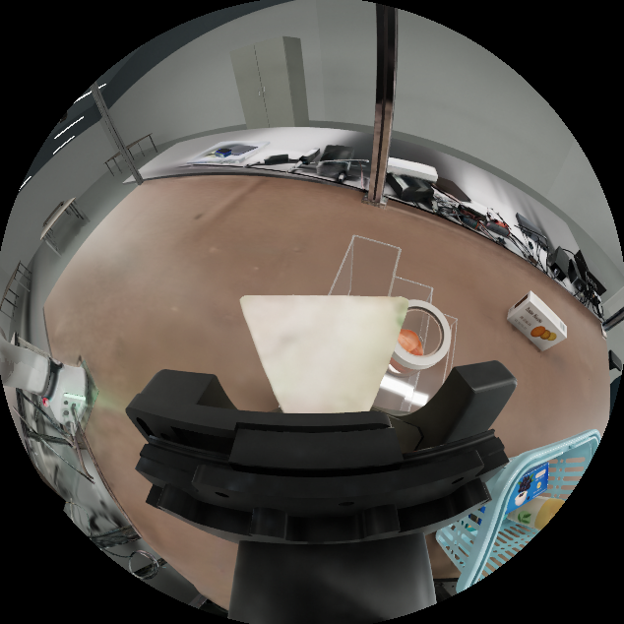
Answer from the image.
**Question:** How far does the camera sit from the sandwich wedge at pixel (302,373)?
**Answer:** 0.130 m

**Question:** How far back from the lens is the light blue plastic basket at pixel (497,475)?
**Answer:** 0.153 m

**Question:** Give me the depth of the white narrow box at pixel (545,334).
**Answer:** 0.303 m

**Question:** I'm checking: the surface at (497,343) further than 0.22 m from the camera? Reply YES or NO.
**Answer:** YES

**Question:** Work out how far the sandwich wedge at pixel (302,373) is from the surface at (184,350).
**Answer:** 0.396 m

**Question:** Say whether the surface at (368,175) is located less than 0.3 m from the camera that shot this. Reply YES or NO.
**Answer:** NO

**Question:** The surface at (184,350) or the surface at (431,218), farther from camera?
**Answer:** the surface at (431,218)

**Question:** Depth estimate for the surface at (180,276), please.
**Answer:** 0.519 m

